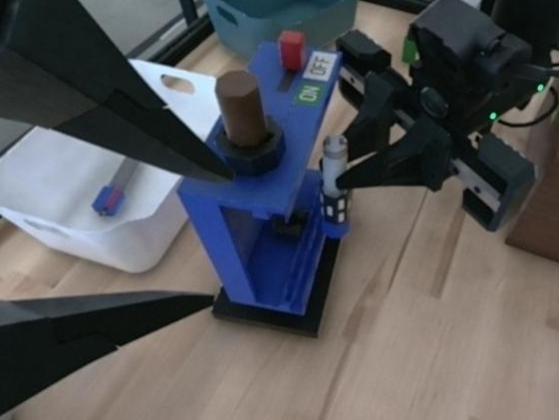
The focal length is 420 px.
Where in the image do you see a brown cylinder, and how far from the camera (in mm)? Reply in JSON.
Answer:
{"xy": [232, 103], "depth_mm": 200}

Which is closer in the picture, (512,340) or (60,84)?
(60,84)

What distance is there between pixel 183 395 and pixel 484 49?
321mm

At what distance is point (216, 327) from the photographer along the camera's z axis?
0.371 metres

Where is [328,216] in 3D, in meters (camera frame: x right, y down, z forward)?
(0.038, 0.005, 0.315)

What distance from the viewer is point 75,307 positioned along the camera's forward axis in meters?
0.111

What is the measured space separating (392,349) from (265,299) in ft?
0.363

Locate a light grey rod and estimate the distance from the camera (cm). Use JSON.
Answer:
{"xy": [330, 153], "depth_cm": 26.1}

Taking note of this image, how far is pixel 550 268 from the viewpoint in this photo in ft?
1.166

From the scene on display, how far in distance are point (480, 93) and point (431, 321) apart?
0.193 m

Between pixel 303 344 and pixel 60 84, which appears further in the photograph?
pixel 303 344

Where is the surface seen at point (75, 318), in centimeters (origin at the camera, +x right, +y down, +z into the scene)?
(-4.3, 2.3, 10.3)

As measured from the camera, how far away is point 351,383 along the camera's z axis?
328 mm

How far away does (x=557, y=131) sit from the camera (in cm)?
29.7

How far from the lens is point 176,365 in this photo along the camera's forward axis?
0.357 meters

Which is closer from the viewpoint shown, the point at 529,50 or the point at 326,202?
the point at 529,50

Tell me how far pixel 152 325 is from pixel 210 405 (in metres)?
0.244

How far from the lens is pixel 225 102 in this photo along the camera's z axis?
20.1cm

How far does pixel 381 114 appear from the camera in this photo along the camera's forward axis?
0.956 ft
